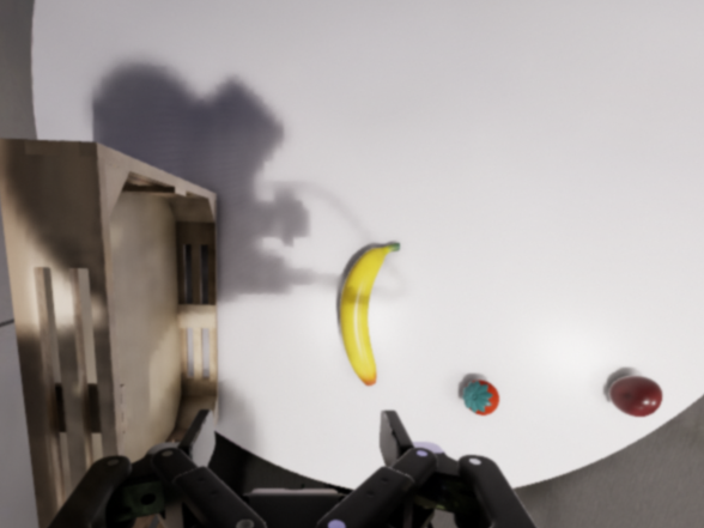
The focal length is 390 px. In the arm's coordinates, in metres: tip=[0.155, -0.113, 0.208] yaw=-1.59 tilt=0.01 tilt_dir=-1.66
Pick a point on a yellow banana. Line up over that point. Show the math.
Yellow banana: pixel (362, 283)
Where the gripper would land: (300, 308)
Offset right in the image ≈ 0.073 m
Offset up in the image ≈ 0.037 m
Image right, in the arm's axes = (cos(yaw), sin(yaw)) = (cos(-1.59), sin(-1.59)) = (-0.019, -1.000)
Image up, in the arm's axes = (-sin(yaw), cos(yaw)) = (1.000, -0.019)
Move = offset right · image right + offset up · image up = 0.073 · (-0.019, -1.000) + 0.037 · (1.000, -0.019) = (0.036, -0.074) m
New position = tip + move = (0.155, -0.113) + (0.036, -0.074) = (0.191, -0.187) m
Distance to move = √(0.036² + (-0.074)²) = 0.082 m
Lined up before moving (within 0.02 m)? 0.082 ≥ 0.02, so no
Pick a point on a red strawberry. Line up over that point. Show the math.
Red strawberry: pixel (475, 400)
Where the gripper would land: (300, 308)
Offset right in the image ≈ 0.222 m
Offset up in the image ≈ -0.113 m
Image right, in the arm's axes = (cos(yaw), sin(yaw)) = (cos(-1.59), sin(-1.59)) = (-0.019, -1.000)
Image up, in the arm's axes = (-sin(yaw), cos(yaw)) = (1.000, -0.019)
Move = offset right · image right + offset up · image up = 0.222 · (-0.019, -1.000) + (-0.113) · (1.000, -0.019) = (-0.117, -0.220) m
New position = tip + move = (0.155, -0.113) + (-0.117, -0.220) = (0.038, -0.333) m
Distance to move = √((-0.117)² + (-0.220)²) = 0.249 m
Lined up before moving (within 0.02 m)? 0.249 ≥ 0.02, so no
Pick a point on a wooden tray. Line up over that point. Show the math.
Wooden tray: pixel (125, 346)
Where the gripper would land: (300, 308)
Offset right in the image ≈ -0.156 m
Offset up in the image ≈ -0.002 m
Image right, in the arm's axes = (cos(yaw), sin(yaw)) = (cos(-1.59), sin(-1.59)) = (-0.019, -1.000)
Image up, in the arm's axes = (-sin(yaw), cos(yaw)) = (1.000, -0.019)
Move = offset right · image right + offset up · image up = -0.156 · (-0.019, -1.000) + (-0.002) · (1.000, -0.019) = (0.001, 0.156) m
New position = tip + move = (0.155, -0.113) + (0.001, 0.156) = (0.156, 0.043) m
Distance to move = √(0.001² + 0.156²) = 0.156 m
Lined up before moving (within 0.02 m)? 0.156 ≥ 0.02, so no
